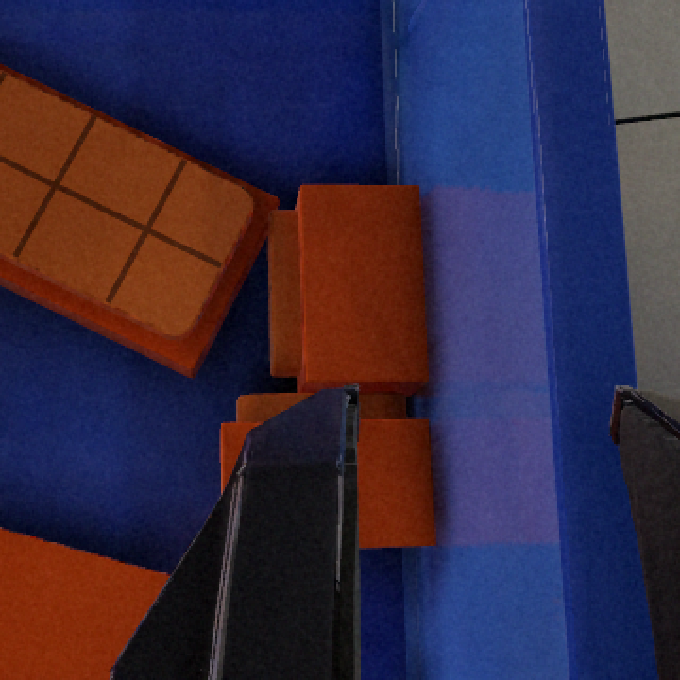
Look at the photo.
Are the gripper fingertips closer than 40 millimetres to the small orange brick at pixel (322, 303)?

No

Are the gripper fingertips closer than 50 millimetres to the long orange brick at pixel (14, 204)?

No

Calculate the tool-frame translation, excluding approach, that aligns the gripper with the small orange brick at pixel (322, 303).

Left: 16 millimetres, down: 21 millimetres

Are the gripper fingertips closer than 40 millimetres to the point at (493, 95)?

No

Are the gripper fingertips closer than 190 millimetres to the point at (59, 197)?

Yes

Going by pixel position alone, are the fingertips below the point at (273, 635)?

No

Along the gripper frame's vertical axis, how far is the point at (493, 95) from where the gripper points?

Up: 15 millimetres

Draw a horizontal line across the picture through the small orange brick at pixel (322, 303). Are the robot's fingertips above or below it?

Below

